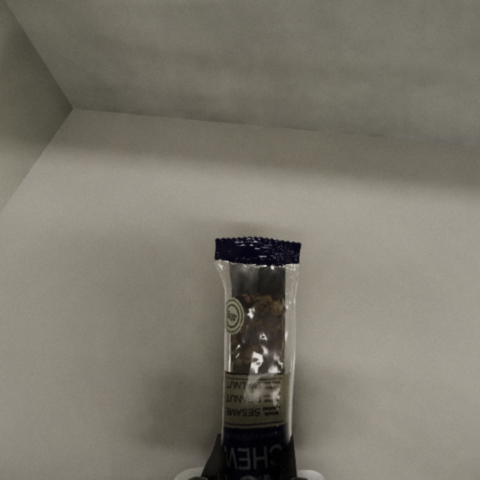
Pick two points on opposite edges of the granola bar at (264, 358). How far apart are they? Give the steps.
Physical span ≈ 3.6 cm
Opposite edges: (224, 357), (294, 360)
Apparent span = √((294 - 224)² + (360 - 357)²) = 70 px
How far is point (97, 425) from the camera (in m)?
0.19
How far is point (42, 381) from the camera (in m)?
0.20
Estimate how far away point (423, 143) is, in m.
0.31
